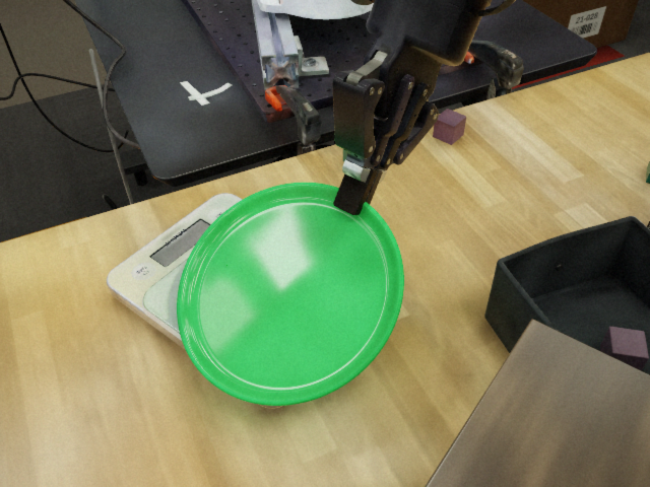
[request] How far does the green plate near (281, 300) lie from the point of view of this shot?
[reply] Roughly 474 millimeters.
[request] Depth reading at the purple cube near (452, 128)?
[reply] Roughly 690 millimeters.
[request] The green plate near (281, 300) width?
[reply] Roughly 175 millimeters.
